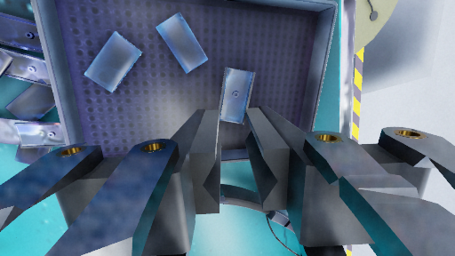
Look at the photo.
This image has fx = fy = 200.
real length of the loose cover near (107, 62)? 2.8 cm
